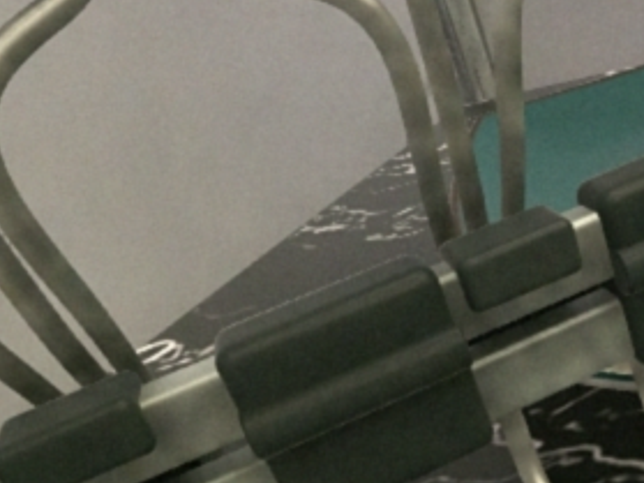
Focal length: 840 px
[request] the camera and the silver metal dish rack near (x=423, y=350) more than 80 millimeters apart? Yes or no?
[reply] Yes
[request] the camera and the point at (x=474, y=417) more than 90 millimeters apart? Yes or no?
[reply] Yes
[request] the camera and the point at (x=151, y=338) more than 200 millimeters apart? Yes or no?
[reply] Yes
